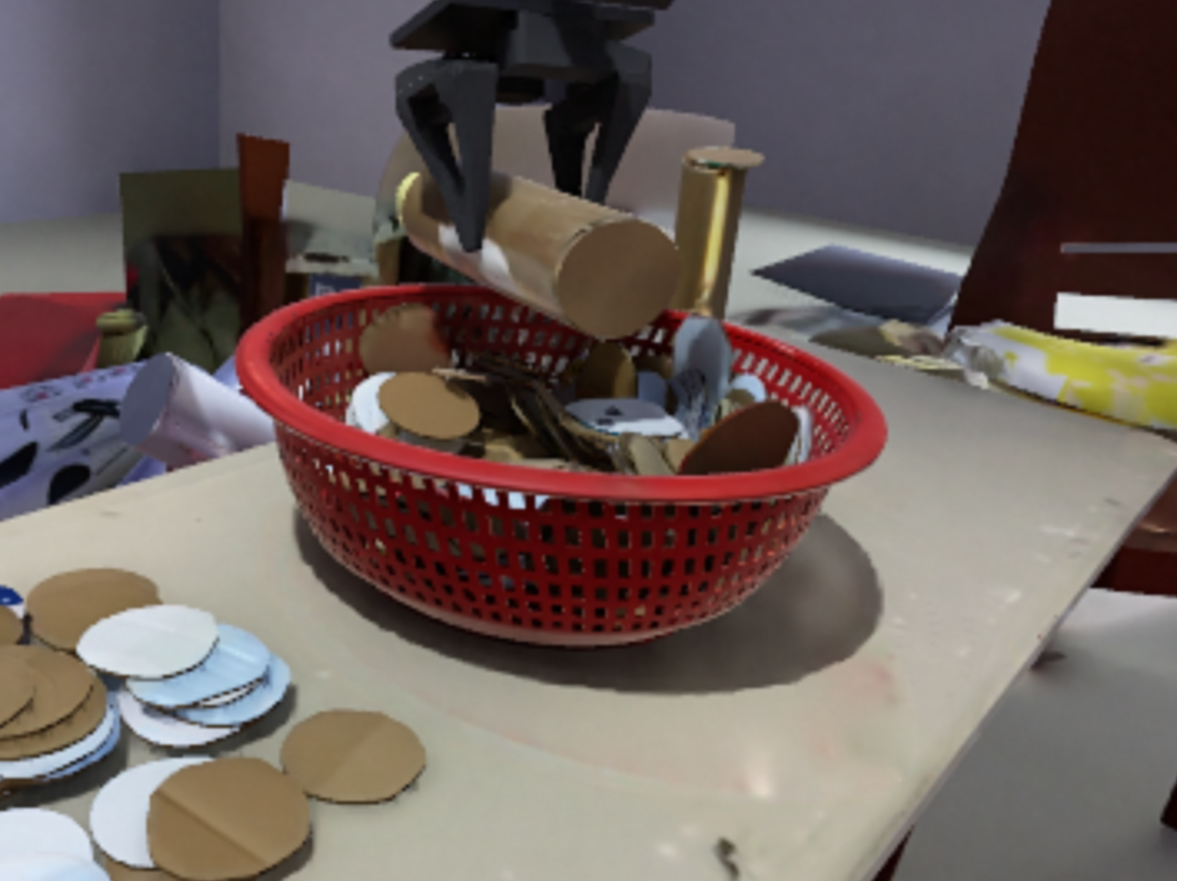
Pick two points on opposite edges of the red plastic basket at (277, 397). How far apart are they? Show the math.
Real size ≈ 22.4 cm
Opposite edges: (272, 431), (817, 513)
Size in the image = sqrt((817 - 272)^2 + (513 - 431)^2) = 551 px
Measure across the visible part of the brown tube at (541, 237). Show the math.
Real size ≈ 5.2 cm
Opposite edges: (520, 302), (558, 189)
Size in the image = sqrt((558 - 520)^2 + (302 - 189)^2) = 119 px
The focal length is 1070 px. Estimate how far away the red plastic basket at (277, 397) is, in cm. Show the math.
Distance = focal length * real size / size in the image = 1070 * 22.4 / 551 = 43.5 cm
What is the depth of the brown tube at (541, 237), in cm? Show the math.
Distance = focal length * real size / size in the image = 1070 * 5.2 / 119 = 46.8 cm
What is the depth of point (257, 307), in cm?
179.6
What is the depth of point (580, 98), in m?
0.51
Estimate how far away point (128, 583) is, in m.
0.47
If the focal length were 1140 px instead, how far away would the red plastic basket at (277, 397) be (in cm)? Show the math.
Distance = focal length * real size / size in the image = 1140 * 22.4 / 551 = 46.3 cm
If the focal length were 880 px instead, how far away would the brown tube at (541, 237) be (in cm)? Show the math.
Distance = focal length * real size / size in the image = 880 * 5.2 / 119 = 38.5 cm
